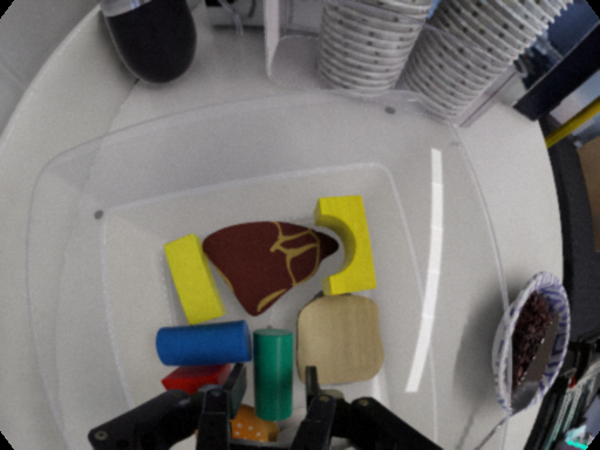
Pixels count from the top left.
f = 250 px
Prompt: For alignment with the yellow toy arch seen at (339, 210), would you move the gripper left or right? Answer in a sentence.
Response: To center on the yellow toy arch, the arm must translate right.

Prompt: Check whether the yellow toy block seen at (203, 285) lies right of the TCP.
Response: No.

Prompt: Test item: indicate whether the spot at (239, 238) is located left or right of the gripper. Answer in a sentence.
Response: Measured against the claw, the spot at (239, 238) lies left.

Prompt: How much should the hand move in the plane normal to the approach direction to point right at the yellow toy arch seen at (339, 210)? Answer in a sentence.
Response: The in-plane displacement from the gripper axis to the yellow toy arch seen at (339, 210) amounts to 0.041 m right and 0.111 m up.

